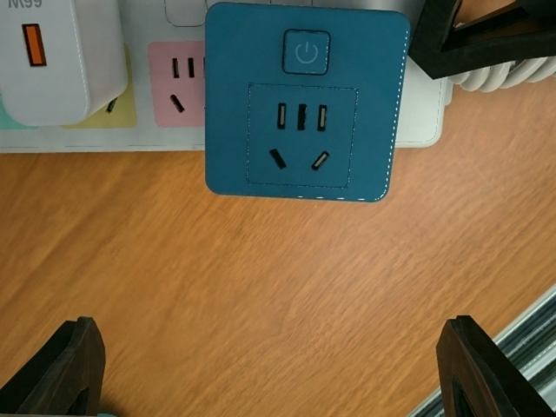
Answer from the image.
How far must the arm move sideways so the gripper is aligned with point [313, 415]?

From here, 24 mm right.

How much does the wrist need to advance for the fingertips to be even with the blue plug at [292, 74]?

About 76 mm along the axis.

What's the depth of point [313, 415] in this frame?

Maybe 317 mm.

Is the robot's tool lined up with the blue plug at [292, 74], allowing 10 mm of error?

no

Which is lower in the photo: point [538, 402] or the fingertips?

In the photo, point [538, 402] appears lower than the fingertips.

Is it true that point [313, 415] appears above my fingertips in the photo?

No.

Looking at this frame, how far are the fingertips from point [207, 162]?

About 69 mm straight-line.

